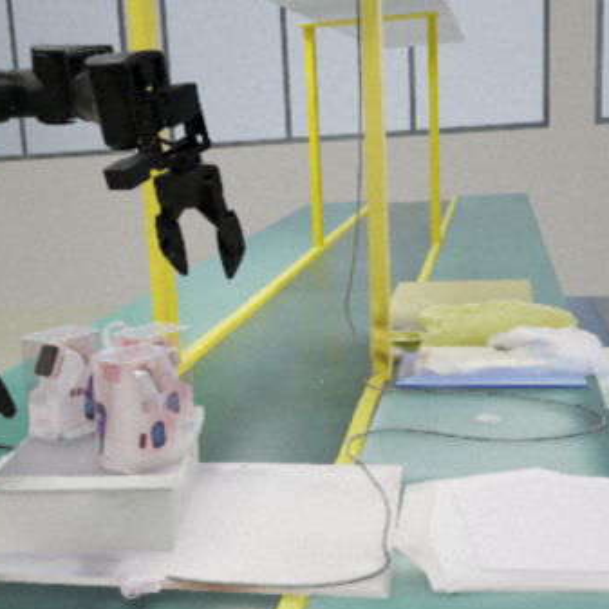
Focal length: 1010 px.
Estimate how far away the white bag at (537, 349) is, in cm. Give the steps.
Real size ≈ 19.0 cm
Endpoints: (496, 349), (603, 349)
Apparent size = 603 - 496 = 107 px
Depth = focal length * real size / apparent size = 1010 * 19.0 / 107 = 179.3 cm
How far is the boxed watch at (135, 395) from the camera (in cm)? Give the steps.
Real size ≈ 15.1 cm
Endpoints: (132, 345), (142, 473)
Apparent size = sqrt((142 - 132)^2 + (473 - 345)^2) = 128 px
Depth = focal length * real size / apparent size = 1010 * 15.1 / 128 = 119.1 cm
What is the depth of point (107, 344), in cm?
217.4
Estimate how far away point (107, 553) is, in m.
1.177
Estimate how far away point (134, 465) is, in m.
1.149
